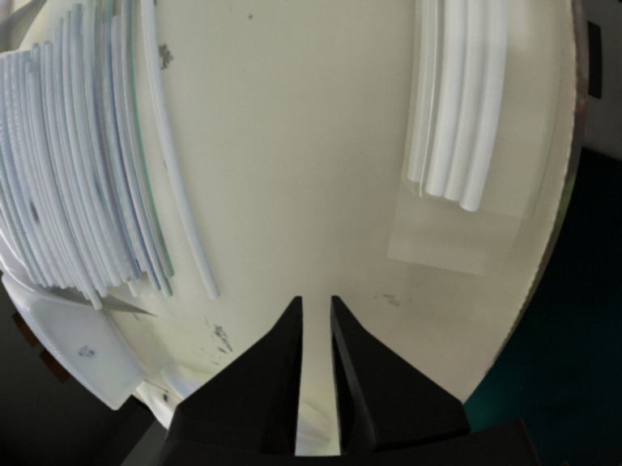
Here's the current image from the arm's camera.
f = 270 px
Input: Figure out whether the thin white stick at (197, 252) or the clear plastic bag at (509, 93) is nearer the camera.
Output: the clear plastic bag
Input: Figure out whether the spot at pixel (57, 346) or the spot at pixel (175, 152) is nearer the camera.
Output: the spot at pixel (175, 152)
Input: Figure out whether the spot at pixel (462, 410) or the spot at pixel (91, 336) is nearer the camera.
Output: the spot at pixel (462, 410)
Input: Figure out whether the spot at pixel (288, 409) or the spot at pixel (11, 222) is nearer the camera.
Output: the spot at pixel (288, 409)
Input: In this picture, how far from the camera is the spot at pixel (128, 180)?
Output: 14.9 centimeters
